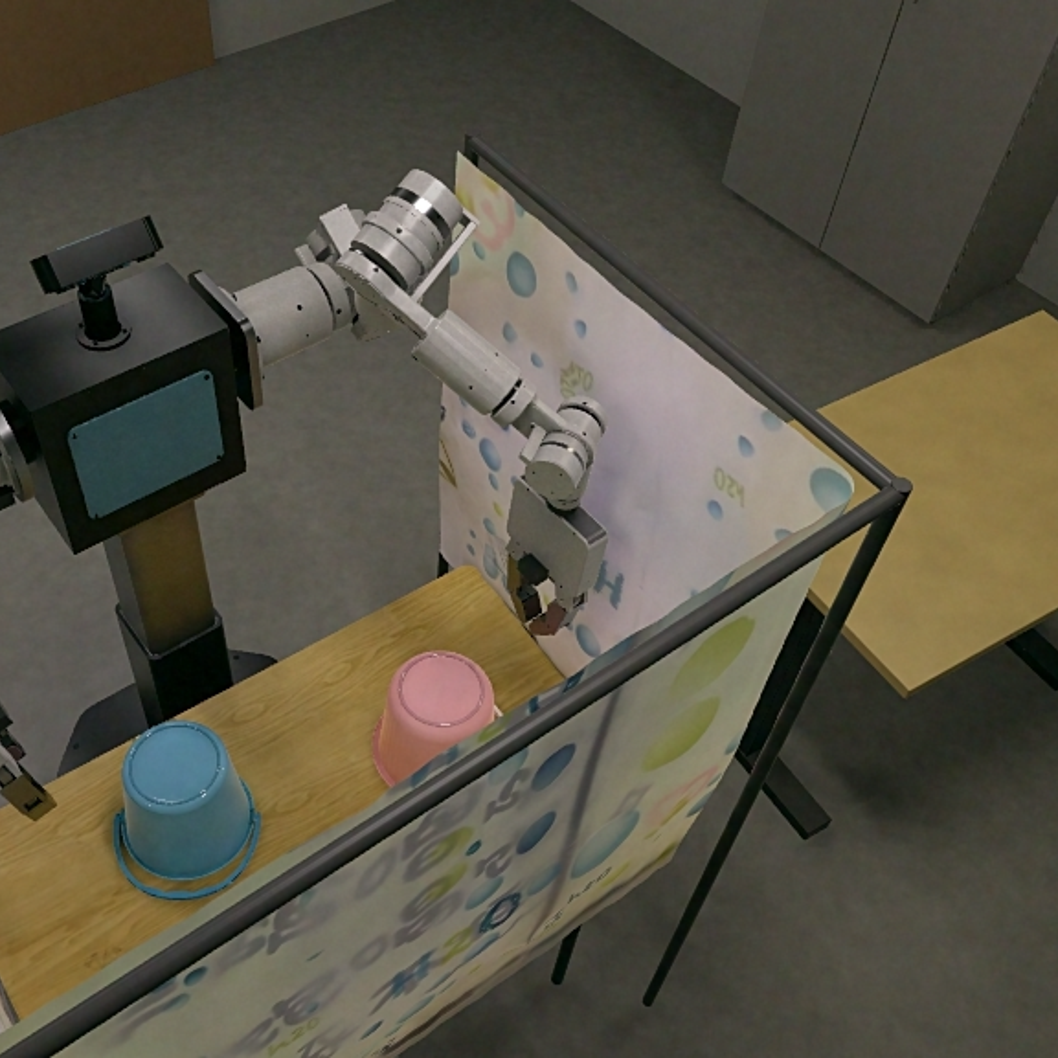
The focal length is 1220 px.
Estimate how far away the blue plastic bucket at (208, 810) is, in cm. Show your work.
Actual size ~ 26.3 cm
Edges: (187, 722), (187, 899)
Size in the image = 899 - 722 = 177 px
Depth = focal length * actual size / size in the image = 1220 * 26.3 / 177 = 181.3 cm
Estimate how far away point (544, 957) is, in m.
2.504
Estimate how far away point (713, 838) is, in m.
2.683
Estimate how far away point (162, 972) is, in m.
0.926
